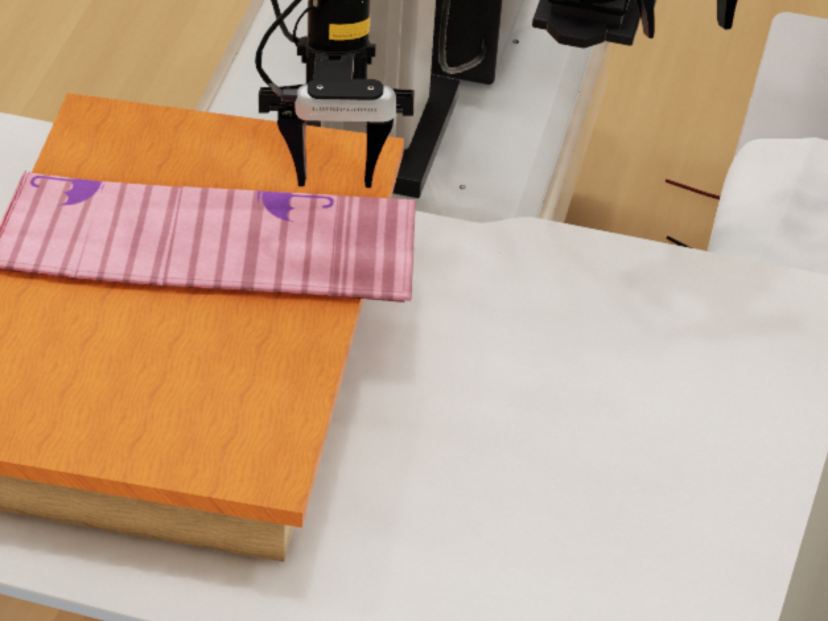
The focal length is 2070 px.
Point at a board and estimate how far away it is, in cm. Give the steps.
Position in the image: (136, 379)
Opposite edges: (108, 529), (151, 285)
Size in the image = sqrt((151 - 108)^2 + (529 - 285)^2) = 248 px
Physical size ≈ 24.4 cm
Depth = focal length * physical size / size in the image = 2070 * 24.4 / 248 = 203.7 cm
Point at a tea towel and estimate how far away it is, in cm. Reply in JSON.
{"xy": [53, 221], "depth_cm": 203.8}
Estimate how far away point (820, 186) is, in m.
2.598
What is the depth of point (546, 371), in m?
2.021
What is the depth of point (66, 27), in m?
3.638
